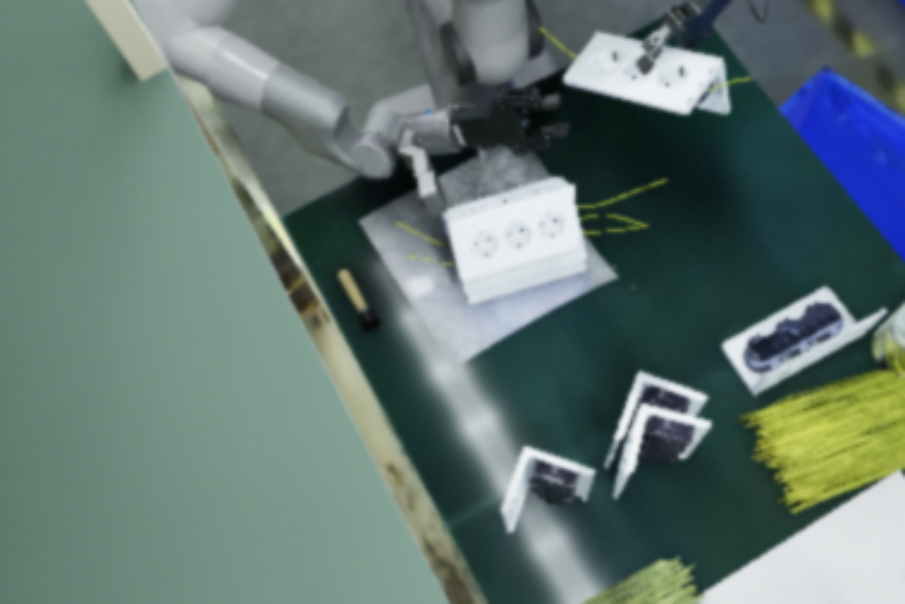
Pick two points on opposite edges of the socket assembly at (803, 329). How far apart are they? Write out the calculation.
True size ≈ 8.6 cm
Opposite edges: (790, 305), (819, 357)
Apparent size = √((819 - 790)² + (357 - 305)²) = 60 px
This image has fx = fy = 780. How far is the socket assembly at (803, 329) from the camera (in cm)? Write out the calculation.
Depth = focal length × true size / apparent size = 780 × 8.6 / 60 = 111.8 cm
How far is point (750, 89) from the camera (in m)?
1.25
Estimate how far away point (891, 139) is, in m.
1.41
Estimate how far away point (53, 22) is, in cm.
74.9
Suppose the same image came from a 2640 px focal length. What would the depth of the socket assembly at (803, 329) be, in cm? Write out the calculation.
Depth = focal length × true size / apparent size = 2640 × 8.6 / 60 = 378.4 cm
